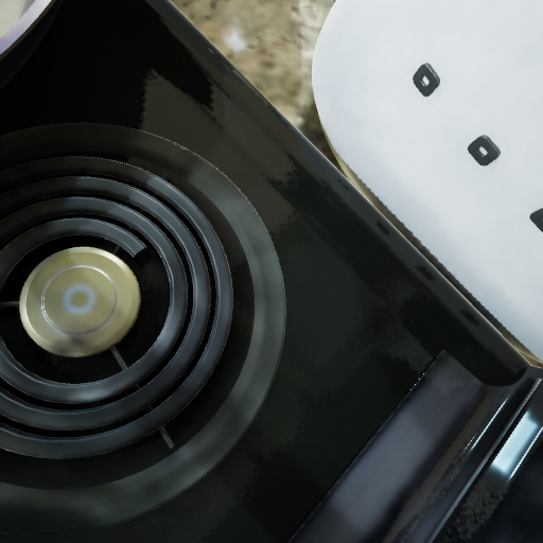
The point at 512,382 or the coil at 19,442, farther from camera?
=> It's the point at 512,382.
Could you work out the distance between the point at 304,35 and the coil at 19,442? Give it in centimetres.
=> Roughly 32.2 centimetres.
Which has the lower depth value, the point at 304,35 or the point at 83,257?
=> The point at 83,257, it seems.
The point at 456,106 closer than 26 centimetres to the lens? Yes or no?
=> Yes.
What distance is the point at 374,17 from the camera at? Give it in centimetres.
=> I'd estimate 17.7 centimetres.
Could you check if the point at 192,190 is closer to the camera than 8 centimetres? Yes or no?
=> No.
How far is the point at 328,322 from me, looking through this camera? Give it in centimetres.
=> Roughly 18.6 centimetres.
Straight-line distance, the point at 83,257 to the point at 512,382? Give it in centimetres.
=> roughly 21.3 centimetres
